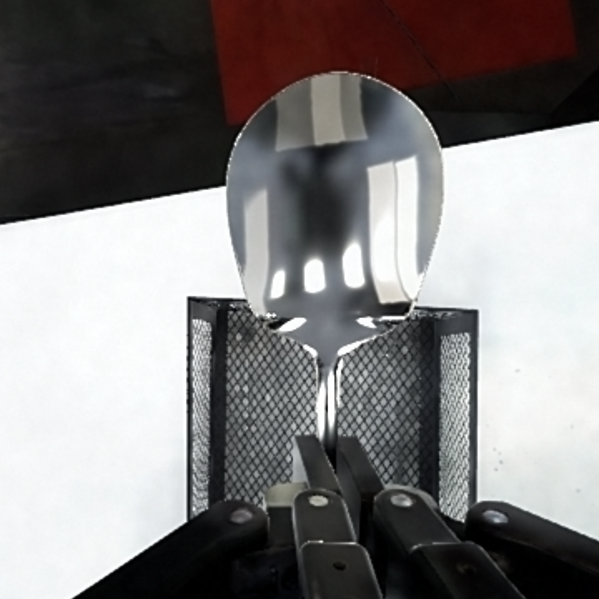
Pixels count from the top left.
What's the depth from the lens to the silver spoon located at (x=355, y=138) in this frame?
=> ~16.6 centimeters.
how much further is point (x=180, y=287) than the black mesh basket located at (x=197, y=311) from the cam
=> ~5.0 centimeters.
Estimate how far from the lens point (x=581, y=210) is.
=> ~25.5 centimeters.
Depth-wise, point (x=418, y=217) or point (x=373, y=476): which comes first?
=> Point (x=373, y=476).
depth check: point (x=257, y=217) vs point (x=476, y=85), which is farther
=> Point (x=476, y=85).
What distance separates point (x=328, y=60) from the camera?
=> ~101.9 centimeters.
